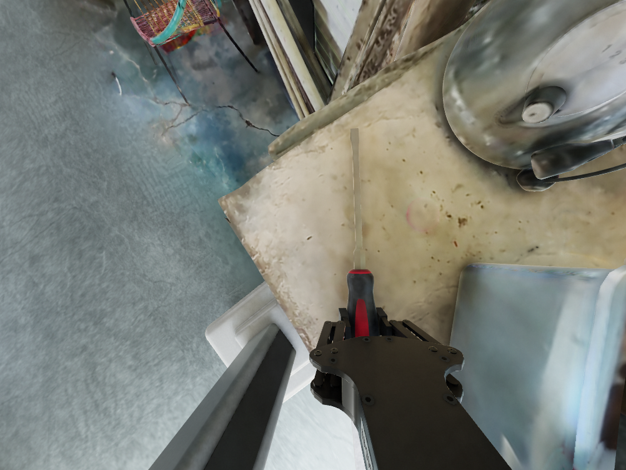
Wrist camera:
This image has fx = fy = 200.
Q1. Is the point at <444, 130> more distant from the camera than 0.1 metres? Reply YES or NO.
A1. YES

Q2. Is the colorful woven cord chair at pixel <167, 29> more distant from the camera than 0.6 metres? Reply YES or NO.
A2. YES

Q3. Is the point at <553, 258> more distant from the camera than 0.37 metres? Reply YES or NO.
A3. NO

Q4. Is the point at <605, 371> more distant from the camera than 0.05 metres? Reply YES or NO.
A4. YES

